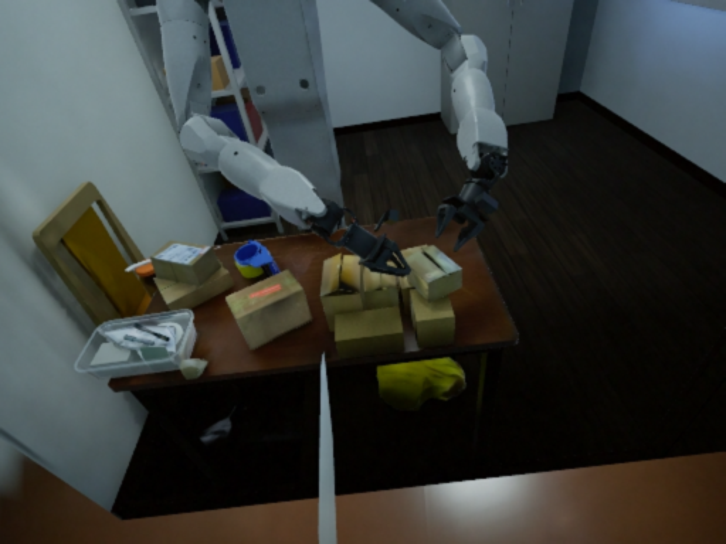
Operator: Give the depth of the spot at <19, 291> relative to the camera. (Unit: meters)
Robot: 1.18 m
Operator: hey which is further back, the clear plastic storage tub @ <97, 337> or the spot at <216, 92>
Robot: the spot at <216, 92>
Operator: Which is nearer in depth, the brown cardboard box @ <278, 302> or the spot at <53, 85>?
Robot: the brown cardboard box @ <278, 302>
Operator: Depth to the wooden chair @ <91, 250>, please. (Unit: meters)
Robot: 1.42 m
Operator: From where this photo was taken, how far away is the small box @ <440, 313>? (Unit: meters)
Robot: 0.88 m
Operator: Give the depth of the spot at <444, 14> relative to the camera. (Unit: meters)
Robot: 1.10 m
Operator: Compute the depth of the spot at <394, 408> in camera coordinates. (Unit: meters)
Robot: 1.66 m
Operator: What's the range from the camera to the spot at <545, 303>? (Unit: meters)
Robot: 1.99 m
